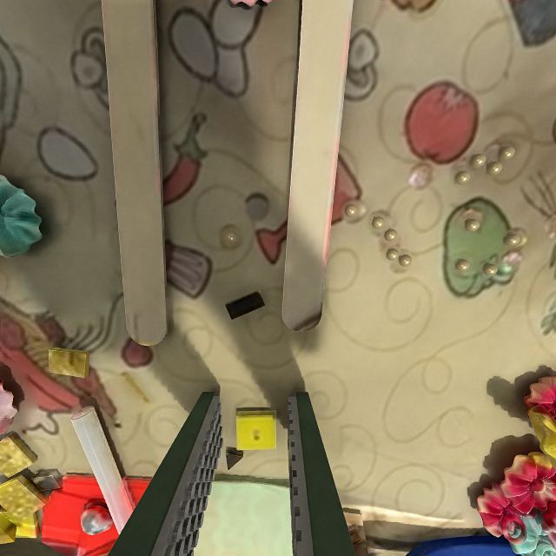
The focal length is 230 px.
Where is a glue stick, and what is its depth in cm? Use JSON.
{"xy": [111, 493], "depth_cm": 9.3}
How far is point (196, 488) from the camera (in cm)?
6.3
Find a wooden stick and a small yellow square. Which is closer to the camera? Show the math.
Wooden stick: at (327, 46), depth ≈ 6.8 cm
Small yellow square: at (251, 436), depth ≈ 9.4 cm
Depths: 6.8 < 9.4
Closer: wooden stick
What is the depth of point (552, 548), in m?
0.095
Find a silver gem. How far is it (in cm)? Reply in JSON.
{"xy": [95, 518], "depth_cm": 9.7}
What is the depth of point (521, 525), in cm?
9.6
